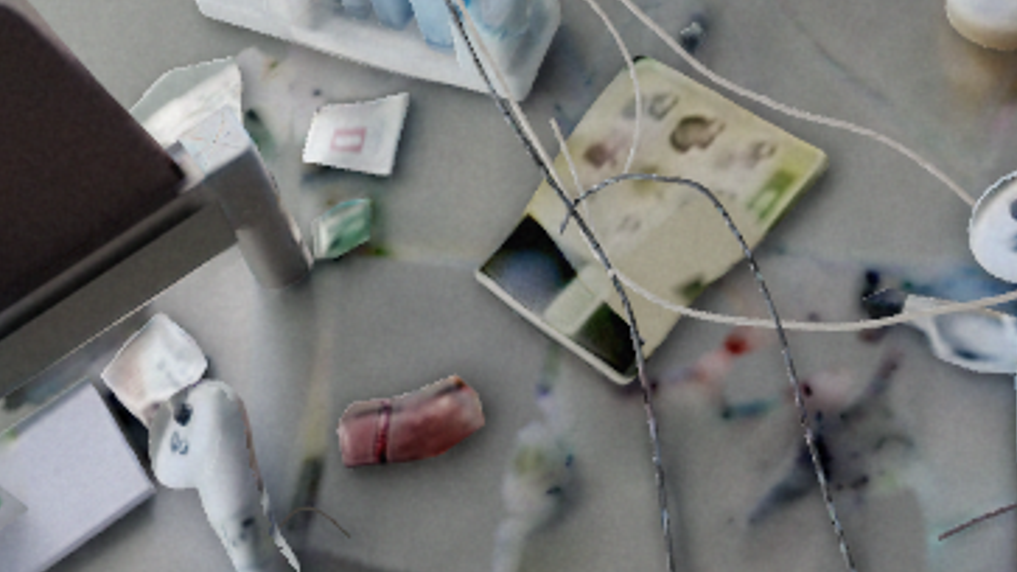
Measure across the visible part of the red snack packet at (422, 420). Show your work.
Physical size ≈ 8.4 cm
Opposite edges: (339, 444), (481, 405)
Apparent size = √((481 − 339)² + (444 − 405)²) = 147 px
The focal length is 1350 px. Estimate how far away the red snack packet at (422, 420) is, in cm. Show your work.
Distance from the camera = focal length × physical size ÷ apparent size = 1350 × 8.4 ÷ 147 = 77.1 cm
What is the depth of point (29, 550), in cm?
78.4
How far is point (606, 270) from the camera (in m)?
0.765
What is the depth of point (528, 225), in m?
0.825
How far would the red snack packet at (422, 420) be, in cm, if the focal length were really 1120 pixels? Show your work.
Distance from the camera = focal length × physical size ÷ apparent size = 1120 × 8.4 ÷ 147 = 64.0 cm
